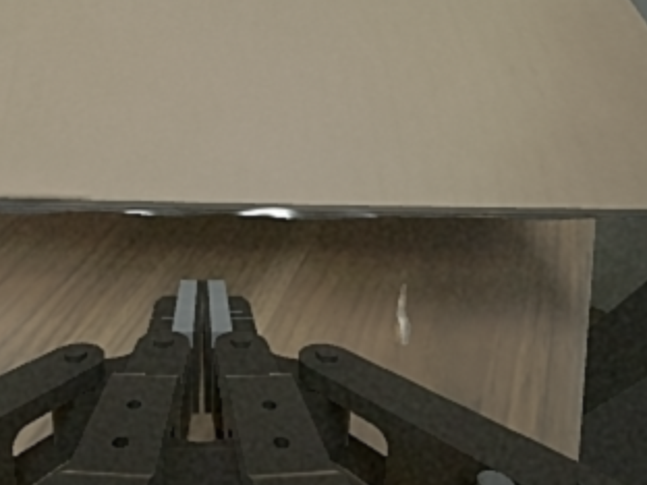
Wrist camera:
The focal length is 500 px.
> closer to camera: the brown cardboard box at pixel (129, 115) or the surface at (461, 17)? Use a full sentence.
Checking the brown cardboard box at pixel (129, 115) against the surface at (461, 17), the one with less depth is the brown cardboard box at pixel (129, 115).
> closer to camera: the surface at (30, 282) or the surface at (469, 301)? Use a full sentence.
Comparing the surface at (30, 282) and the surface at (469, 301), the smaller distance from the camera belongs to the surface at (30, 282).
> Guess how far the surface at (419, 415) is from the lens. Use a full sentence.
The camera is separated from the surface at (419, 415) by 9.7 cm.
